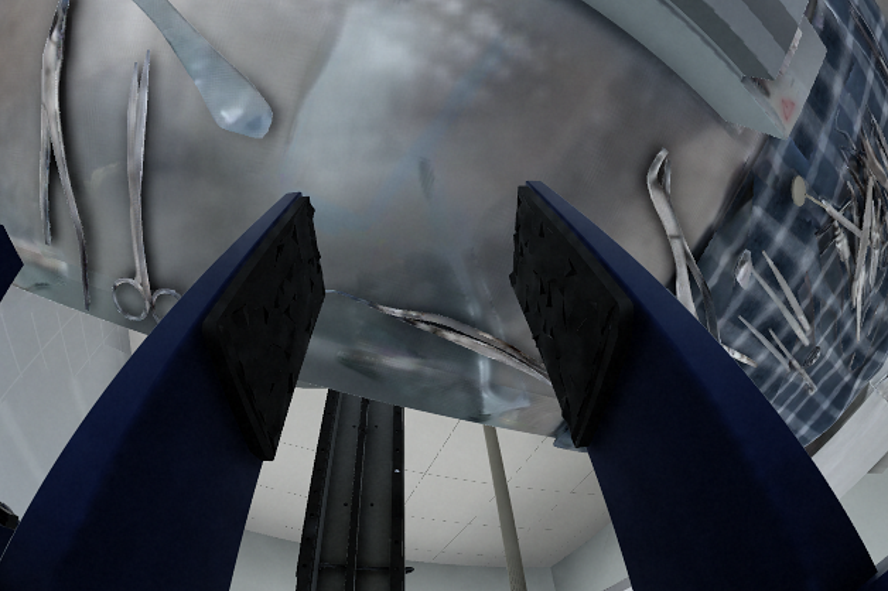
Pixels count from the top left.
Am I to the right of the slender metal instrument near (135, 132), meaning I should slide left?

yes

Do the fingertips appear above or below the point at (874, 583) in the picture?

above

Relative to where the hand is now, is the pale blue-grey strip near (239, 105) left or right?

left

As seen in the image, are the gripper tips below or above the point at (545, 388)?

above

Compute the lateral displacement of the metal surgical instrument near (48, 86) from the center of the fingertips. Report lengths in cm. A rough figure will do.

19 centimeters left

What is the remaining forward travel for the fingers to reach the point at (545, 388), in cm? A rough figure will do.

about 10 centimeters

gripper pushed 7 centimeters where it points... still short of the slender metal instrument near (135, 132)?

yes

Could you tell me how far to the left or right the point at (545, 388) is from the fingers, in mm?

86 millimeters right

